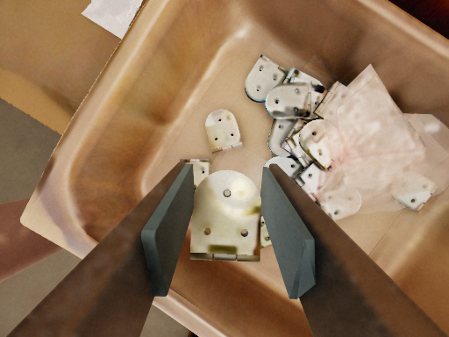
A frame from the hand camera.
Is the silver hinge @ (285, 92)'s width bigger than 0.8 inches?

yes

How long would a straight line from the silver hinge @ (285, 92) to the hinge @ (224, 224) be? Roughly is fine.

~5 inches

